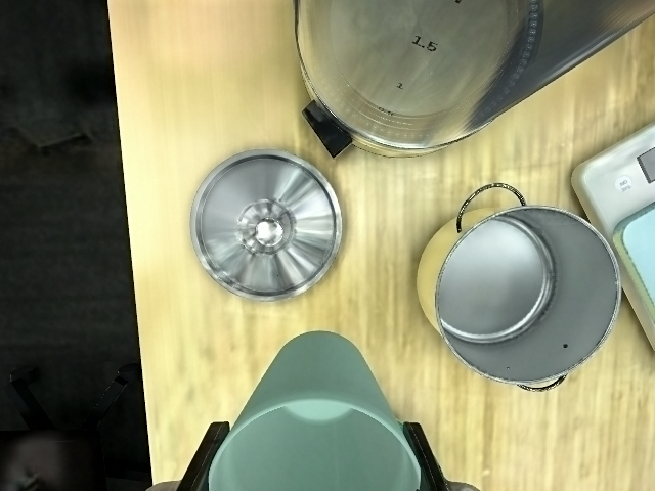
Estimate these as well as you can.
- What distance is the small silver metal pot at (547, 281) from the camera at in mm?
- 260 mm
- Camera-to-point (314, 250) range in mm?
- 252 mm
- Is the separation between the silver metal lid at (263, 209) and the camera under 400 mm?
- yes
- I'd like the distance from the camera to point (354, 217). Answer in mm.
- 256 mm
